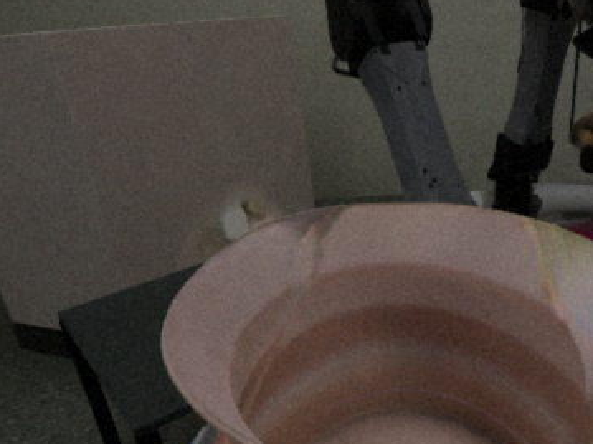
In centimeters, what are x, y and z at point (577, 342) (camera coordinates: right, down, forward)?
(11.3, 4.8, 19.3)

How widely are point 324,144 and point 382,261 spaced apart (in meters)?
1.995

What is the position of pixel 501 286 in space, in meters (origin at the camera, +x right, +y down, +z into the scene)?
(0.096, 0.030, 0.230)

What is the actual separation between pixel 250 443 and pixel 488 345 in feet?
0.545

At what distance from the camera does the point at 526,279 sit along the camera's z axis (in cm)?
22.2

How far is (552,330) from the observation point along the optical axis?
207mm

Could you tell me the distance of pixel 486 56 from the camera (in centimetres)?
194.9

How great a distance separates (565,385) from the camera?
202mm

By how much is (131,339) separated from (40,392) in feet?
2.432

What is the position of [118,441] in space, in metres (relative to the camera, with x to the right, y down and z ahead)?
(-0.287, 0.364, 0.887)

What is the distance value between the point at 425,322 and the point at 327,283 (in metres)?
0.058

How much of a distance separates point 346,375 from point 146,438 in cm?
35.4

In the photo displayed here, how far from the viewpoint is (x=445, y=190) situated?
19.09 inches

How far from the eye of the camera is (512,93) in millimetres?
1973

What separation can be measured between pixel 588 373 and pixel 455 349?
8.2 centimetres

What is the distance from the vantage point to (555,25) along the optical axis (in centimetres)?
68.7

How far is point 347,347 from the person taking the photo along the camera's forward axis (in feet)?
0.884

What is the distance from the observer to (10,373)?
137.9 cm
